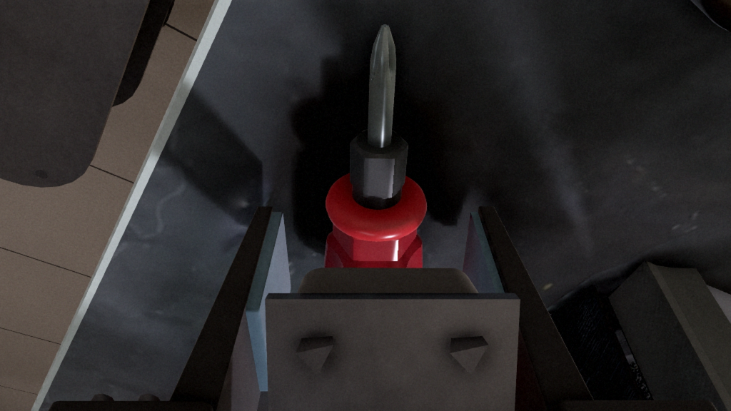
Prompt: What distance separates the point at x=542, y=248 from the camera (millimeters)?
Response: 169 mm

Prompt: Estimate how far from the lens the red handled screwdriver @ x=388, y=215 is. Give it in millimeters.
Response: 127 mm

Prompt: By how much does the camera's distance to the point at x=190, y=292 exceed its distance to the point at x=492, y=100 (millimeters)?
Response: 55 mm

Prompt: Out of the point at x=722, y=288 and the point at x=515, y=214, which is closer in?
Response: the point at x=515, y=214

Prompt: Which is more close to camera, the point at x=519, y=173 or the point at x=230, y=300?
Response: the point at x=230, y=300

